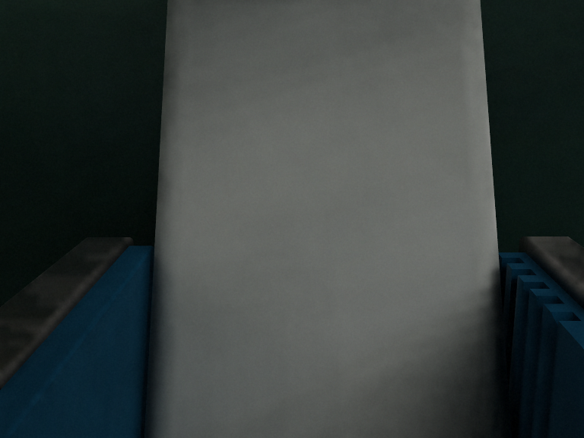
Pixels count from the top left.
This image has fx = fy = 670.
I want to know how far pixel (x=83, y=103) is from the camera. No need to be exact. 15 centimeters
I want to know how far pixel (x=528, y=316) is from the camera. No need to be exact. 7 centimeters
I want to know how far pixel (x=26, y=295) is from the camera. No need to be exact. 6 centimeters
